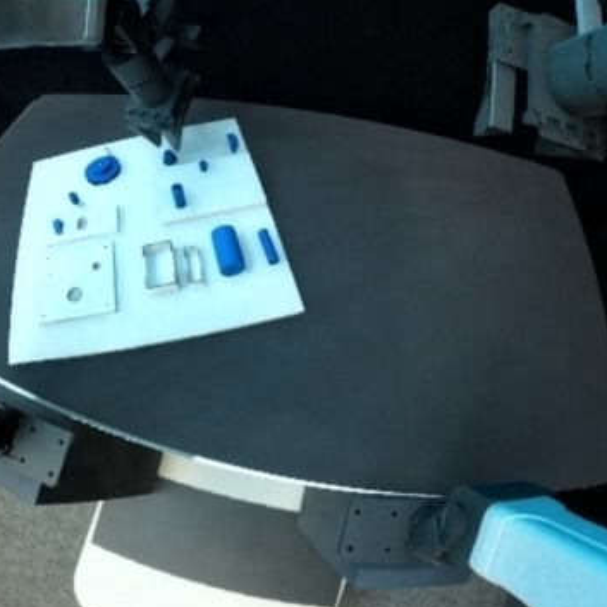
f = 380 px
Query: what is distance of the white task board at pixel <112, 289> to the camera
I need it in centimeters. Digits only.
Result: 43
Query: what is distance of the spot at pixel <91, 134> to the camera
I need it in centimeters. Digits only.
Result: 57
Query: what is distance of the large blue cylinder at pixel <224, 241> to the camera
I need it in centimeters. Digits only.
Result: 45
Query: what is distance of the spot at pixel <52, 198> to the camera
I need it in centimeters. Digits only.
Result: 49
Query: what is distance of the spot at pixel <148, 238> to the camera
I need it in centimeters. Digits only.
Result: 48
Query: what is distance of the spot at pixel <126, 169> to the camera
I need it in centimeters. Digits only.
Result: 53
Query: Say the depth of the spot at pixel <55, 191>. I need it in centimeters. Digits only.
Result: 50
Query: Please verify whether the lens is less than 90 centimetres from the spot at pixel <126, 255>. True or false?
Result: True.
